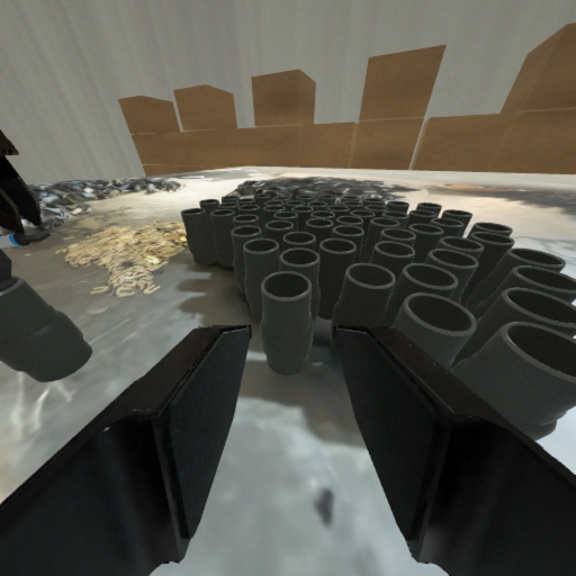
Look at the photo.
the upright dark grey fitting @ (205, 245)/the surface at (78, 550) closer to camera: the surface at (78, 550)
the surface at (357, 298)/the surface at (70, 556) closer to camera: the surface at (70, 556)
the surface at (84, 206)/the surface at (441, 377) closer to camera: the surface at (441, 377)
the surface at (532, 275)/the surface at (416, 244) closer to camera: the surface at (532, 275)
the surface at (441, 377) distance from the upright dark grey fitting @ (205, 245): 195mm
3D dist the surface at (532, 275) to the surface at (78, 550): 158mm
